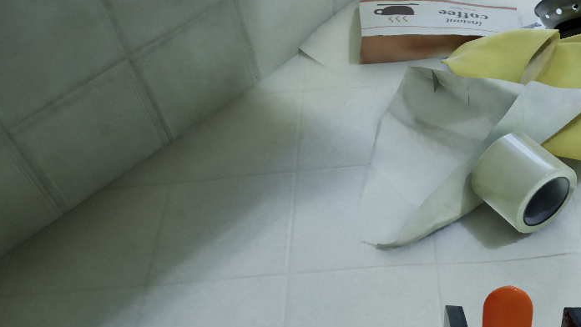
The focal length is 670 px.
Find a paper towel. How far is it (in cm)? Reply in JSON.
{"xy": [420, 154], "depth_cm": 55.3}
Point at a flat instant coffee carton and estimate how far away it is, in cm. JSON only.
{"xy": [393, 8], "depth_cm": 64.9}
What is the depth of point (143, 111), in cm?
56.7
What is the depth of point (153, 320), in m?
0.479
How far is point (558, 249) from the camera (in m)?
0.479
